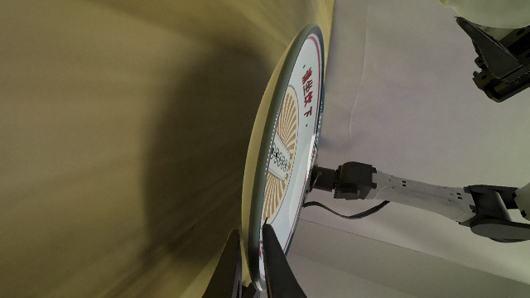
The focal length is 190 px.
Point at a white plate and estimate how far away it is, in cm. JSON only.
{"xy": [290, 136], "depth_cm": 19.0}
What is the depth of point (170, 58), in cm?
8.4
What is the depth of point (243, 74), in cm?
14.5
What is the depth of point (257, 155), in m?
0.070
